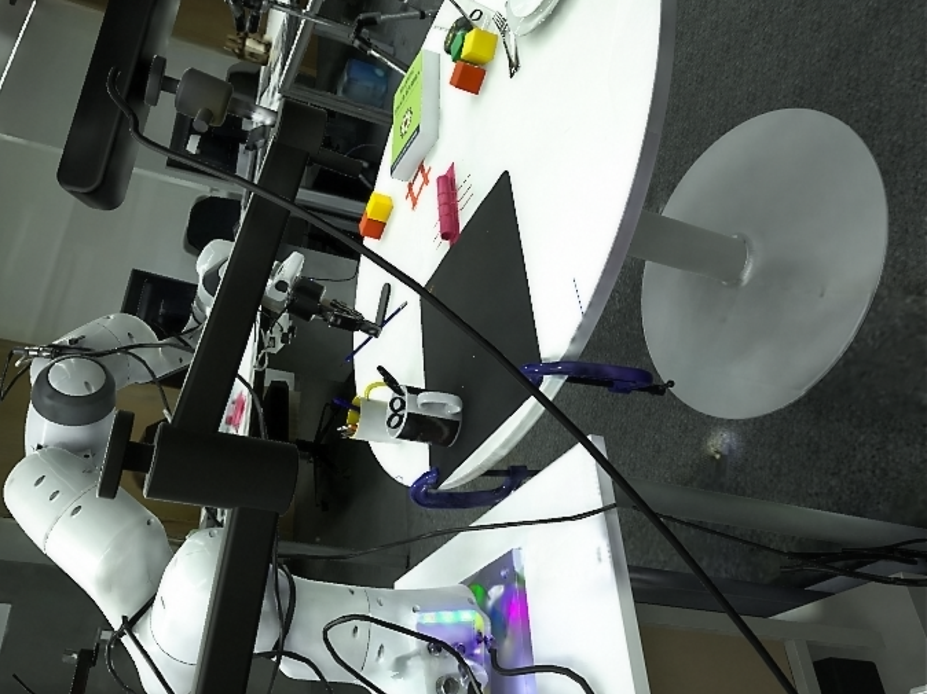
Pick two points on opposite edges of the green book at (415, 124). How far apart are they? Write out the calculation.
Real size ≈ 29.0 cm
Opposite edges: (413, 173), (419, 50)
Size in the image = sqrt((419 - 413)^2 + (173 - 50)^2) = 123 px
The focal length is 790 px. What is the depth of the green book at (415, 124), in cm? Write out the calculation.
Distance = focal length * real size / size in the image = 790 * 29.0 / 123 = 186.3 cm
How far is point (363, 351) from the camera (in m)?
1.885
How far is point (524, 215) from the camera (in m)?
1.249
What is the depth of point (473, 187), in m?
1.472
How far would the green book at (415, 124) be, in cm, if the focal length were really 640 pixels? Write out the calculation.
Distance = focal length * real size / size in the image = 640 * 29.0 / 123 = 150.9 cm
